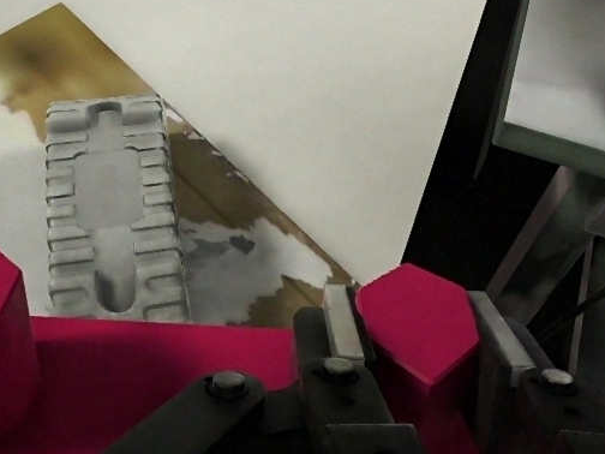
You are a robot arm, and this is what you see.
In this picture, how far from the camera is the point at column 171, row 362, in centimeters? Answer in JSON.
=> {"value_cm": 18.2}
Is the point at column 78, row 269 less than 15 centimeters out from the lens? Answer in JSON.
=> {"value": false}
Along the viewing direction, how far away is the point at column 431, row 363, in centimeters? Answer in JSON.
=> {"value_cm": 14.2}
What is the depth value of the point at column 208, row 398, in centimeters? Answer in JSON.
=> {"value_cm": 11.4}
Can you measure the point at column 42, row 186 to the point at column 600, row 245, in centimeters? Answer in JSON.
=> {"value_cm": 92.8}
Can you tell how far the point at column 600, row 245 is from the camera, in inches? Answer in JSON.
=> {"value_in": 43.0}
